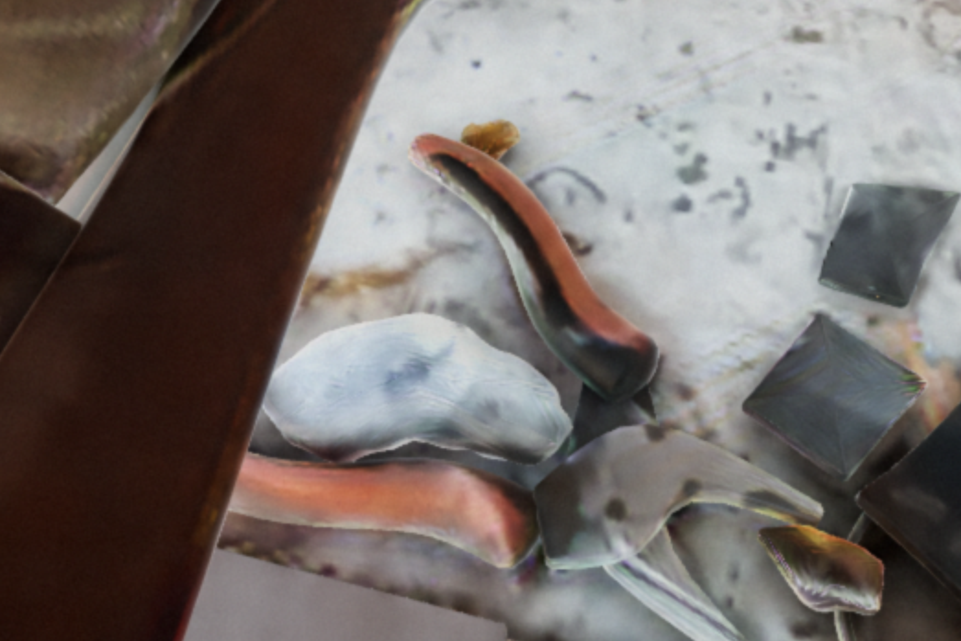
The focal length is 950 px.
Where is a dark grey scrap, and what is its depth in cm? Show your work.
Location: (886, 230)
Edges: (838, 220), (931, 253)
Span in pixels = sqrt((931 - 838)^2 + (253 - 220)^2) = 99 px
Real span: about 2.6 cm
Depth = focal length * real span / span in pixels = 950 * 2.6 / 99 = 24.9 cm
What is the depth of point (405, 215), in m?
0.278
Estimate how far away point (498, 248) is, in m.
0.271
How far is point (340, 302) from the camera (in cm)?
26.6
